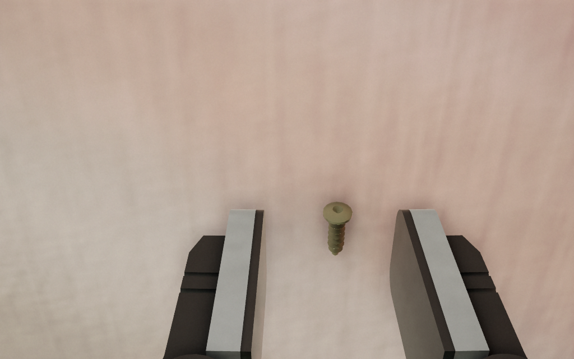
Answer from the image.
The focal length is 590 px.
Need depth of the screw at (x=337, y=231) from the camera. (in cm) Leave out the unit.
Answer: 12.4
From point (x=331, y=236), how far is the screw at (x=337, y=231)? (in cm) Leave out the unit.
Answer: 0.2
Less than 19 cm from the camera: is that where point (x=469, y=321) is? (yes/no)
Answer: Yes
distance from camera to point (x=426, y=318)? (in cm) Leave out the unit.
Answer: 9.6
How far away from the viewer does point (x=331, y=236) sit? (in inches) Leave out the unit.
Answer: 5.0
